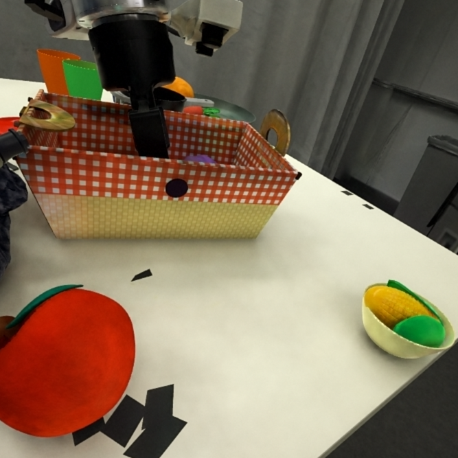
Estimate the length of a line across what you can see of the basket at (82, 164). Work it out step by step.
Real span: about 25.5 cm
Opposite edges: (15, 161), (293, 184)
Span in pixels = sqrt((293 - 15)^2 + (184 - 161)^2) = 279 px
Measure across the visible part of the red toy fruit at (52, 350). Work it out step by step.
Real span: about 6.9 cm
Opposite edges: (29, 302), (88, 424)
Span in pixels = sqrt((88 - 29)^2 + (424 - 302)^2) = 136 px
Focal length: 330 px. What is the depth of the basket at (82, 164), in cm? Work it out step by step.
Depth = focal length * real span / span in pixels = 330 * 25.5 / 279 = 30.2 cm
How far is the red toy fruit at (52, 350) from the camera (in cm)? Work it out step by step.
Depth = focal length * real span / span in pixels = 330 * 6.9 / 136 = 16.7 cm
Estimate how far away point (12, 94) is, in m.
0.654
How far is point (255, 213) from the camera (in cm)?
38.2
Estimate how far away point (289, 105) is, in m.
1.756
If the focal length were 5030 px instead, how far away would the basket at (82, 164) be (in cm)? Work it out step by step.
Depth = focal length * real span / span in pixels = 5030 * 25.5 / 279 = 459.7 cm
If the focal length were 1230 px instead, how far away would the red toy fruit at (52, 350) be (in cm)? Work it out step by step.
Depth = focal length * real span / span in pixels = 1230 * 6.9 / 136 = 62.4 cm
